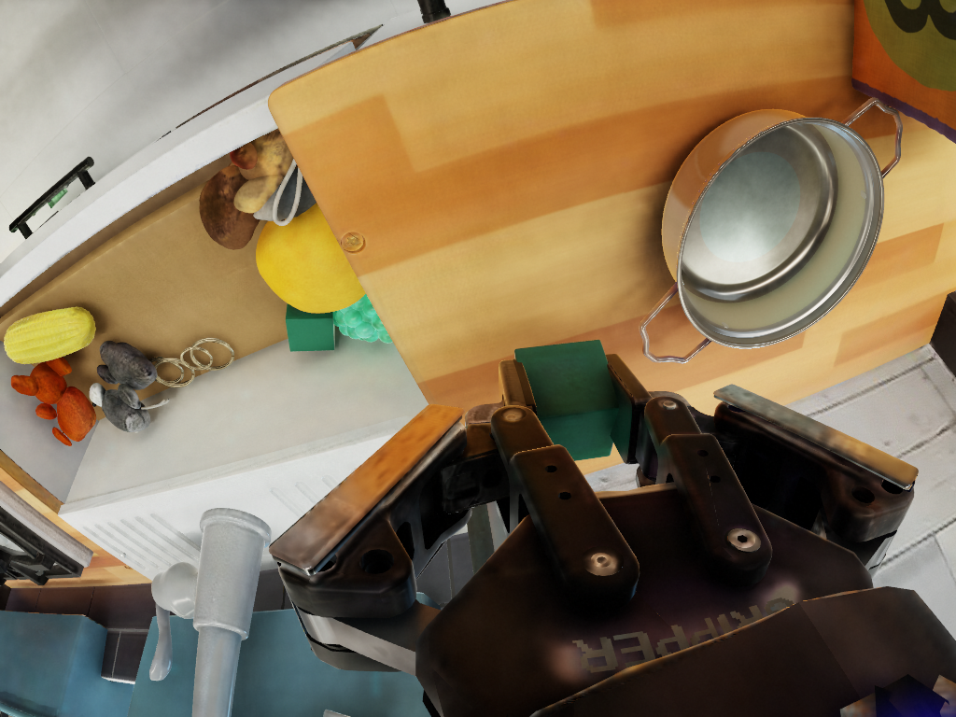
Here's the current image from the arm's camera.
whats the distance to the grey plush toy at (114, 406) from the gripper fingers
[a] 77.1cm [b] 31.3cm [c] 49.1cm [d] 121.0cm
[b] 31.3cm
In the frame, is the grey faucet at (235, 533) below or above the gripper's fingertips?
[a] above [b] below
[b] below
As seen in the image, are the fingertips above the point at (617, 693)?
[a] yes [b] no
[a] yes
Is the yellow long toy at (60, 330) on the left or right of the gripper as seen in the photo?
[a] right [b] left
[b] left
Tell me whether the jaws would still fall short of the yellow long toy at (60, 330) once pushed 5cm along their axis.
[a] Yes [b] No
[a] Yes
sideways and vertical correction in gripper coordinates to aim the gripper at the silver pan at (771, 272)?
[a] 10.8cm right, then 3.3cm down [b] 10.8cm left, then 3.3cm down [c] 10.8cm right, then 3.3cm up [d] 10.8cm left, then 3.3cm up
[c] 10.8cm right, then 3.3cm up
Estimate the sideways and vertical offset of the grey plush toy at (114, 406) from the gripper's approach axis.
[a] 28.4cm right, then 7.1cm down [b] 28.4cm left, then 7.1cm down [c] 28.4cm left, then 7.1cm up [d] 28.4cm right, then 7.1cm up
[b] 28.4cm left, then 7.1cm down
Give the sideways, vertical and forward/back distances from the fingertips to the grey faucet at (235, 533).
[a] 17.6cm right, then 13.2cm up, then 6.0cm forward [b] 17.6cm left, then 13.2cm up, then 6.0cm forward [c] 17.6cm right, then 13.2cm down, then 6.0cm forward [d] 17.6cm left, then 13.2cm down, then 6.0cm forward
[d] 17.6cm left, then 13.2cm down, then 6.0cm forward
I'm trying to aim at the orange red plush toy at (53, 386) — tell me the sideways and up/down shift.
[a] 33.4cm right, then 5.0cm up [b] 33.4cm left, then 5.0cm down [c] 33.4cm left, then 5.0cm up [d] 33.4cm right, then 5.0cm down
[b] 33.4cm left, then 5.0cm down
